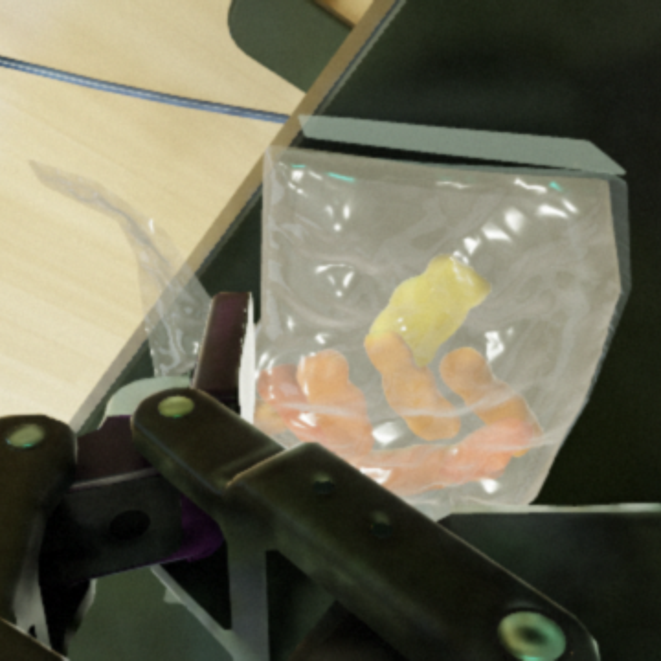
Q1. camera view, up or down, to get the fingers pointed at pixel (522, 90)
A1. up

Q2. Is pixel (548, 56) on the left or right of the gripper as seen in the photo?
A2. right

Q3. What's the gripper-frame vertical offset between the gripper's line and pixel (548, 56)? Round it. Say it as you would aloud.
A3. up by two inches

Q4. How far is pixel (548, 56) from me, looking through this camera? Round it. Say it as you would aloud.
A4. six inches

